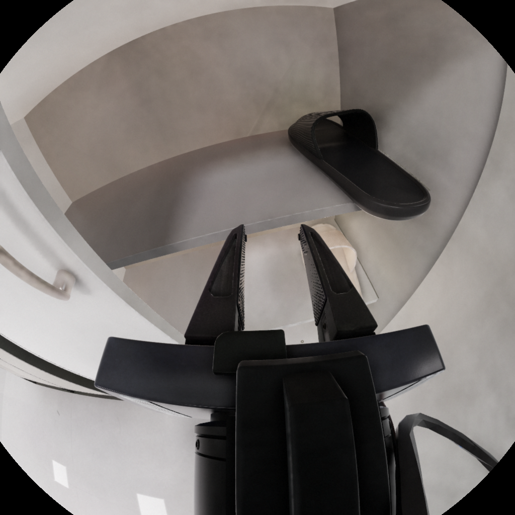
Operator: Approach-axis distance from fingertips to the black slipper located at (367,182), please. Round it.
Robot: 8 cm.
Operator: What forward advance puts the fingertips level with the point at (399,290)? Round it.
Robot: 8 cm.
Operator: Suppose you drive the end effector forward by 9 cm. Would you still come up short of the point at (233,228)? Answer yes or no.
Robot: No.
